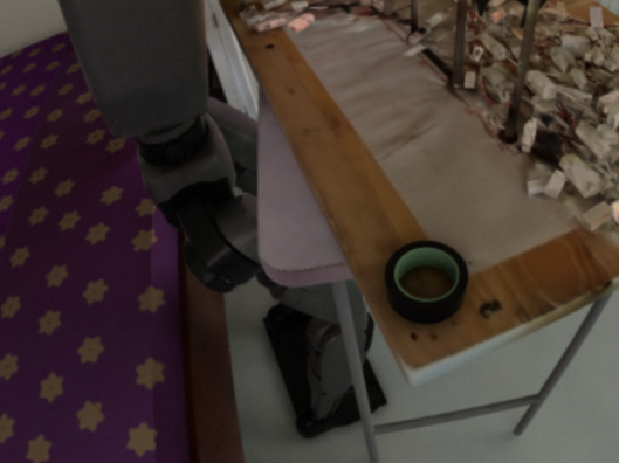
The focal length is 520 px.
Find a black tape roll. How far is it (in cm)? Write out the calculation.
Location: (459, 270)
Edge pixels: (385, 282), (467, 282)
Apparent size = 467 - 385 = 82 px
True size ≈ 5.2 cm
Distance = focal length × true size / apparent size = 520 × 5.2 / 82 = 33.0 cm
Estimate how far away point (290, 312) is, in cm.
125.3
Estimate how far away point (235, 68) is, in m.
1.374
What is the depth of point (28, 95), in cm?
121.7
